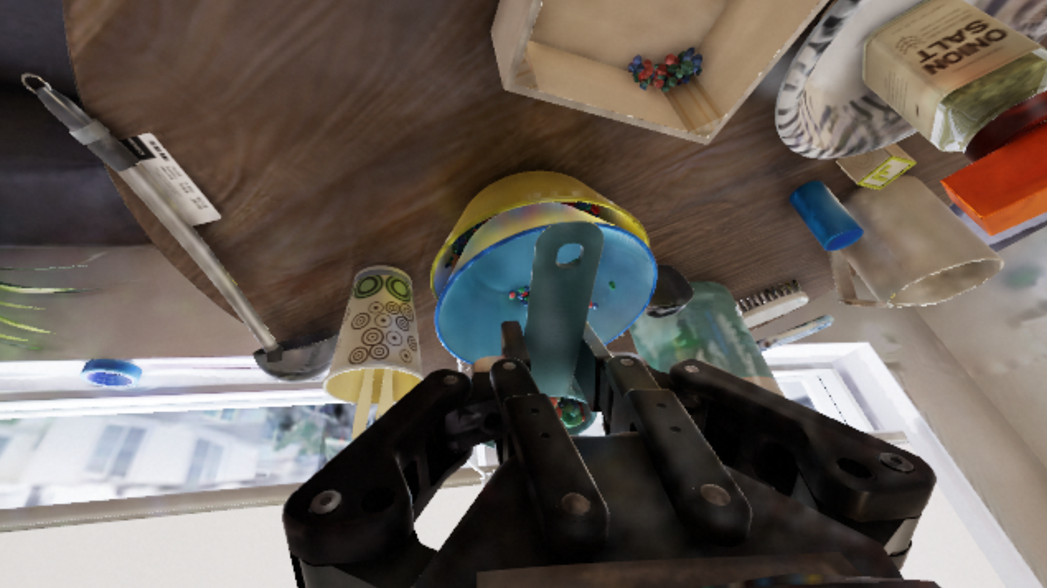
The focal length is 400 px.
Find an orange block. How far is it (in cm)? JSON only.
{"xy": [1021, 165], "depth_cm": 19.5}
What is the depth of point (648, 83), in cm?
25.0
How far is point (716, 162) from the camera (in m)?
0.335
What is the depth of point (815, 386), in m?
1.453
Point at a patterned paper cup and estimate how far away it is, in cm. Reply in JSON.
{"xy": [383, 310], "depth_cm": 36.0}
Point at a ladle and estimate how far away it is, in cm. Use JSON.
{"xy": [137, 163], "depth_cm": 26.9}
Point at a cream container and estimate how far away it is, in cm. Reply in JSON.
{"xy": [914, 226], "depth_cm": 33.8}
